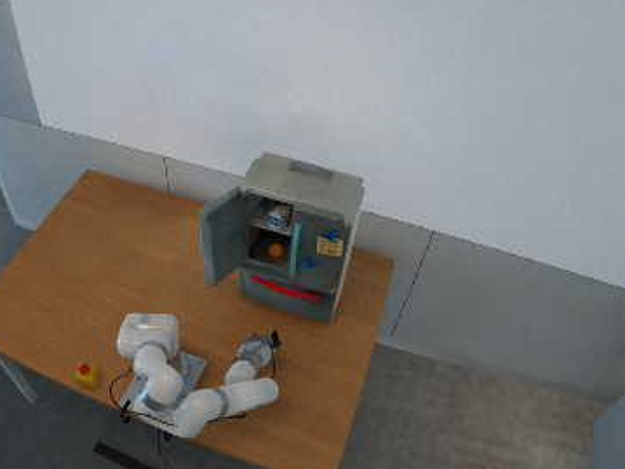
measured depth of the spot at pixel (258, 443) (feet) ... 5
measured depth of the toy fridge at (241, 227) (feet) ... 6
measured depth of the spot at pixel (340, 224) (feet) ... 5
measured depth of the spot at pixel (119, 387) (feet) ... 6
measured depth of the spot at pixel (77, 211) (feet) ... 7
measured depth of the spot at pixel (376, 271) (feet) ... 7
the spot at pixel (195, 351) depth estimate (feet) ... 6
